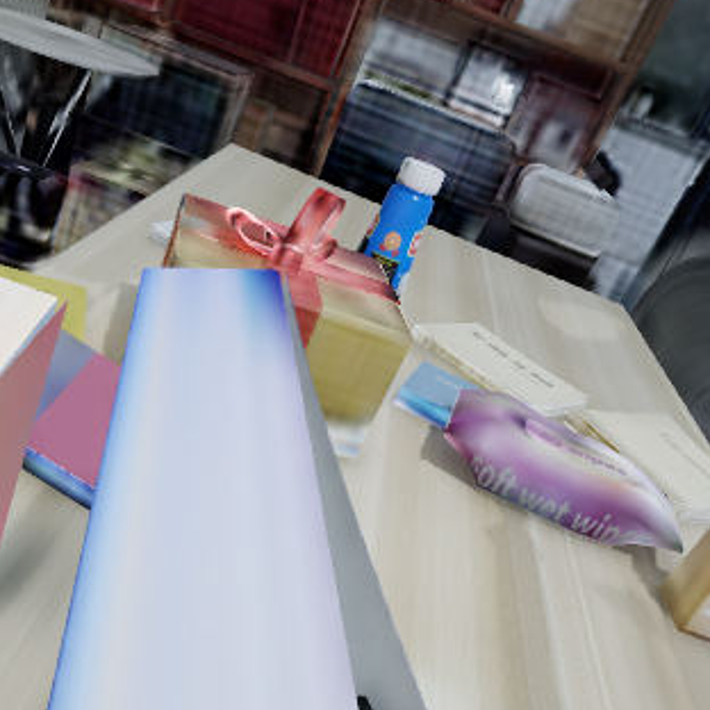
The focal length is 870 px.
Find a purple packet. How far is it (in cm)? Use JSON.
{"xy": [479, 419], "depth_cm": 77.6}
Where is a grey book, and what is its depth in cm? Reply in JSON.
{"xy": [237, 581], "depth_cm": 9.3}
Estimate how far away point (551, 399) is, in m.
1.010
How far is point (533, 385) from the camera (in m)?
1.031
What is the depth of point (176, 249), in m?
0.671
